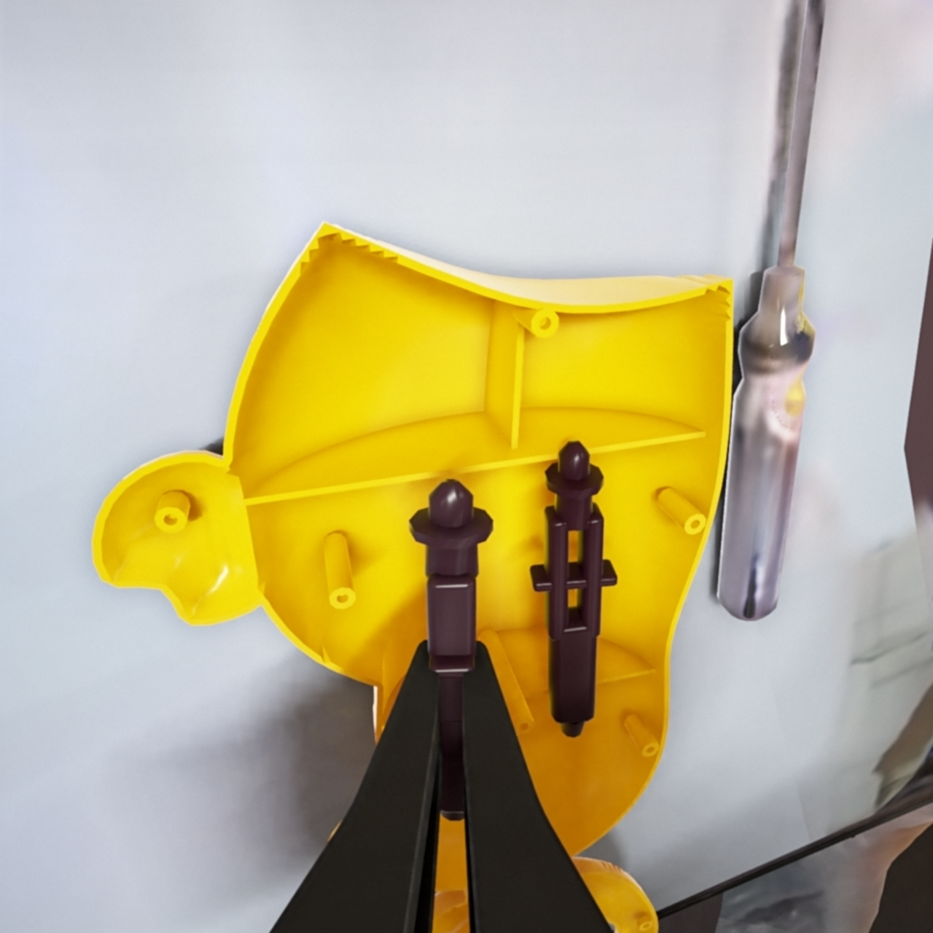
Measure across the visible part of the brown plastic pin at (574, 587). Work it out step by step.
True size ≈ 1.3 cm
Endpoints: (544, 592), (617, 582)
Apparent size = √((617 - 544)² + (592 - 582)²) = 74 px
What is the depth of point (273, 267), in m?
0.111
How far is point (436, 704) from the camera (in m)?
0.089
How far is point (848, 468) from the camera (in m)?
0.169
